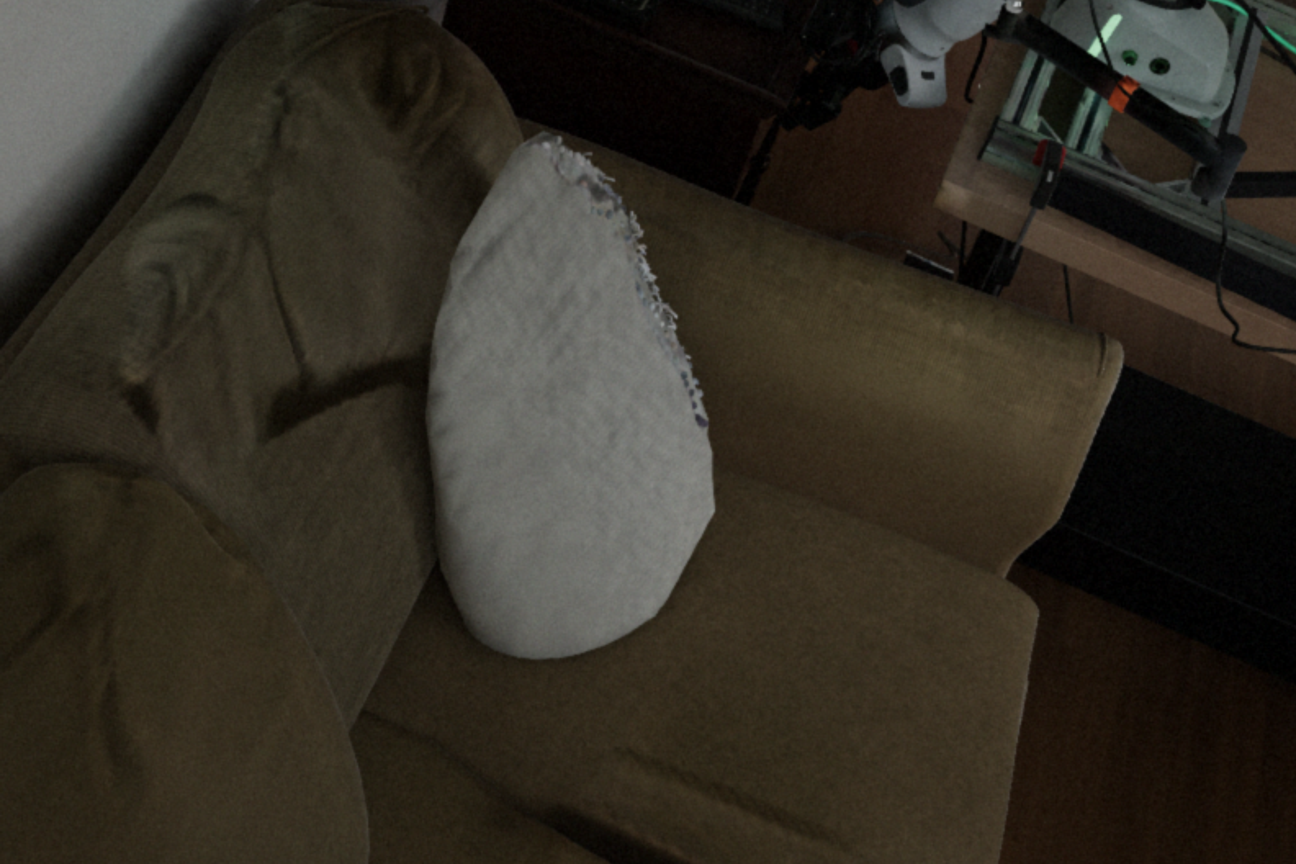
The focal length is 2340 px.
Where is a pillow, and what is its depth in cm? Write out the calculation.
Pixel: (567, 503)
Endpoints: (542, 130), (587, 650)
Apparent size = sqrt((587 - 542)^2 + (650 - 130)^2) = 522 px
Real size: about 48.5 cm
Depth = focal length * real size / apparent size = 2340 * 48.5 / 522 = 217.4 cm
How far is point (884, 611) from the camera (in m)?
2.28
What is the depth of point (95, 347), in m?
1.80
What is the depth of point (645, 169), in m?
2.37
